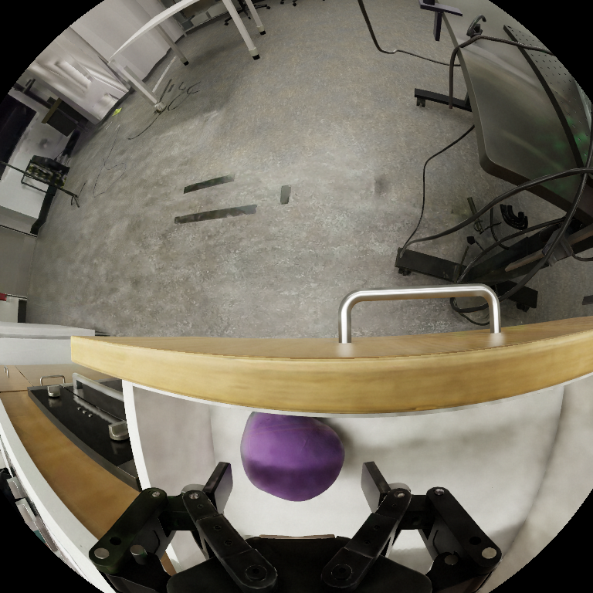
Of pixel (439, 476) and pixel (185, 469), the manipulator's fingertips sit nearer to pixel (185, 469).
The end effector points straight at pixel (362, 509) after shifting 6.2 centimetres to the right and 8.3 centimetres down.
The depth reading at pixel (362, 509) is 16.2 centimetres.
